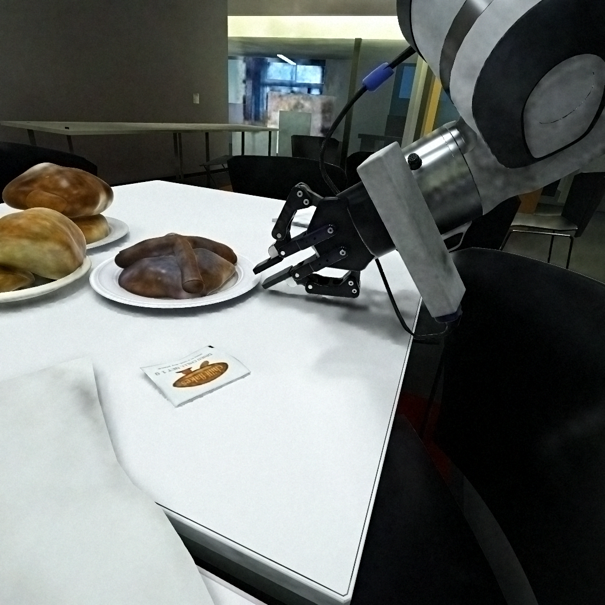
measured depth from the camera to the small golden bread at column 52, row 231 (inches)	14.2
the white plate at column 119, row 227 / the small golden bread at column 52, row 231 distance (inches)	8.1
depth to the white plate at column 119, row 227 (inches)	22.0
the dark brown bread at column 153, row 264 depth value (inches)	15.3
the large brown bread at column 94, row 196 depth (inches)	19.1
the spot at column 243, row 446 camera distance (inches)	8.8
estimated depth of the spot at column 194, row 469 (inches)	8.1
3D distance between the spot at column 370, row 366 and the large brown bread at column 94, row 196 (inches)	16.9
